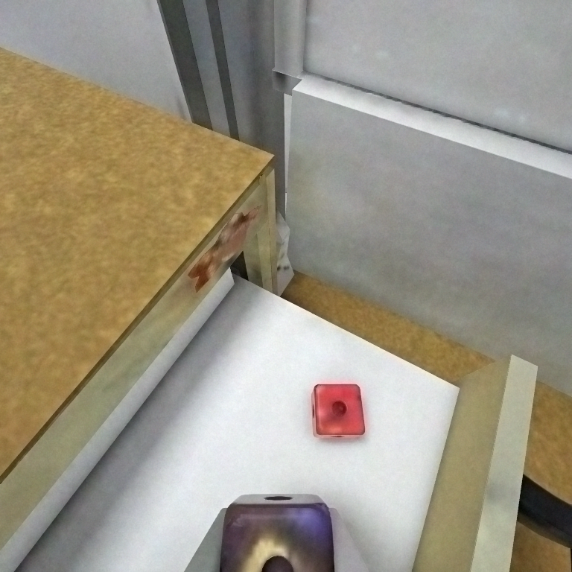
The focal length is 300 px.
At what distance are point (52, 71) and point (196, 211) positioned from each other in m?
0.226

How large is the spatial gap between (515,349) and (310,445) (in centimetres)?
25.7

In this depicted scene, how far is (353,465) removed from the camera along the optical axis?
21.9 centimetres

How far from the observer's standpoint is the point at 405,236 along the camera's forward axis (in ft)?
0.878

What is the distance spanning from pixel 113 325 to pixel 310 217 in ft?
0.713

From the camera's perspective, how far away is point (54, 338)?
0.145 m

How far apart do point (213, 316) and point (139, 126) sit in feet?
0.543

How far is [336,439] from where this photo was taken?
0.747ft

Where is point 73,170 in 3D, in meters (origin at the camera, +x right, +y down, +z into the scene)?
(-0.145, -0.079, 0.203)

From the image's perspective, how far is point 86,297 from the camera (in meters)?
0.156

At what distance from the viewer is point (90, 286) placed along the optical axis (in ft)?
0.523

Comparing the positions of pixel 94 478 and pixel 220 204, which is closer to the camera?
pixel 220 204

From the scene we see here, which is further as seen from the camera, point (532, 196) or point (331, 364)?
point (331, 364)

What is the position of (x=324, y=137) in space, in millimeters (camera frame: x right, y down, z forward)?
(29, -112, 225)

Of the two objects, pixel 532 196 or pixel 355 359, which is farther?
pixel 355 359

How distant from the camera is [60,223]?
0.593 feet

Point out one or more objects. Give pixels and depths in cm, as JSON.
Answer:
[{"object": "red block", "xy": [344, 405], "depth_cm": 21.0}]

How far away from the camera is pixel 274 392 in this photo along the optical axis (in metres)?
0.245
